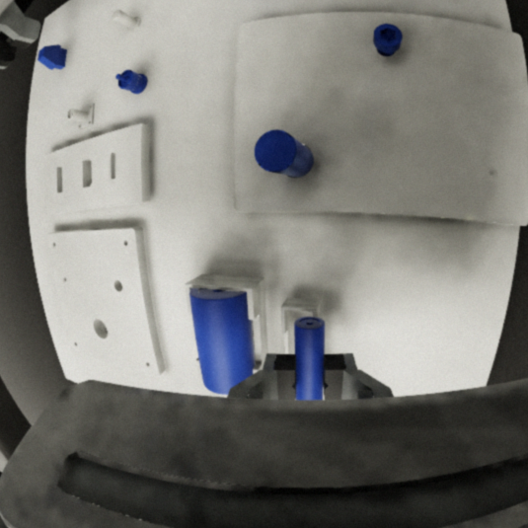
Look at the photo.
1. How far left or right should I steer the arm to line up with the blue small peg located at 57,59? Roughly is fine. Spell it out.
Left twenty centimetres
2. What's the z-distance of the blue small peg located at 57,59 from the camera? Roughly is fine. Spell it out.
Fourteen centimetres
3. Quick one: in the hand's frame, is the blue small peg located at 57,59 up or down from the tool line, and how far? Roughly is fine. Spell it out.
Up twenty-one centimetres
